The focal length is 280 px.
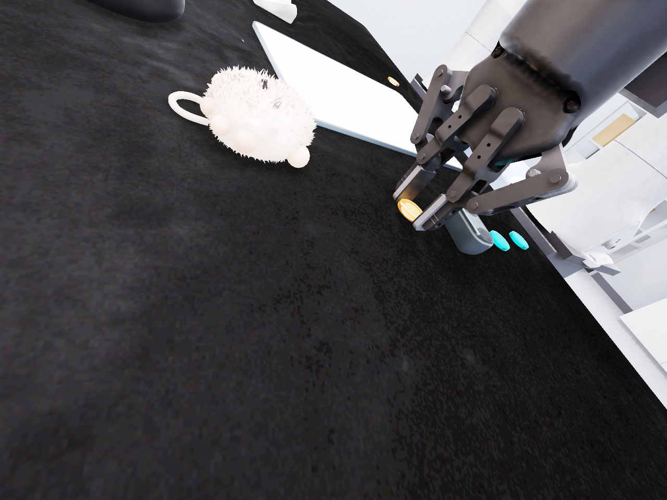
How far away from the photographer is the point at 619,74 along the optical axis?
145 millimetres

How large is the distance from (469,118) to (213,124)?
0.17 metres

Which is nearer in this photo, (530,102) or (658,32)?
(658,32)

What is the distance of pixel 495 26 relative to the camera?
25.67 inches

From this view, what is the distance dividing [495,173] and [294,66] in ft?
0.91

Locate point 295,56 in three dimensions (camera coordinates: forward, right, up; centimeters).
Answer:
(37.6, -5.0, 25.8)

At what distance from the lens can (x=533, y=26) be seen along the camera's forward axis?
0.15 meters

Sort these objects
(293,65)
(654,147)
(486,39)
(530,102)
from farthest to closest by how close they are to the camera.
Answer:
1. (486,39)
2. (654,147)
3. (293,65)
4. (530,102)

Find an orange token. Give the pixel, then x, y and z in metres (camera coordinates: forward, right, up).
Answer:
(411,211), at (0.250, 0.070, 0.034)

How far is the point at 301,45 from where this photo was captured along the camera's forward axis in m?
0.42

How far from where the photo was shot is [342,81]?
41.3 centimetres

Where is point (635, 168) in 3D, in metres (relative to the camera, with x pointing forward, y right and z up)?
(0.394, 0.422, 0.114)

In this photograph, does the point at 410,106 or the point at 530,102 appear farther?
the point at 410,106

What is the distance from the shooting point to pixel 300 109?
0.20m

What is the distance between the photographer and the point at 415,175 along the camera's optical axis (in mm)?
239

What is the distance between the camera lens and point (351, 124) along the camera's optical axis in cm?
32.3

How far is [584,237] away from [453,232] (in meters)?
0.33

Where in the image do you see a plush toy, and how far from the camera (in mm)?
[269, 113], 182 mm

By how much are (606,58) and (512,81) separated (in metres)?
0.05
